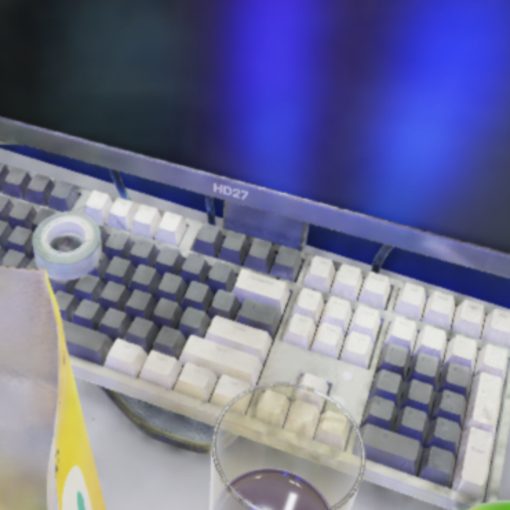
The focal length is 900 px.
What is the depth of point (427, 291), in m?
0.593
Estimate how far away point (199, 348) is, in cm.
55.9
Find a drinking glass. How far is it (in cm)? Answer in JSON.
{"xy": [302, 461], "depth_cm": 52.8}
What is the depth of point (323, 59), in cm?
41.2
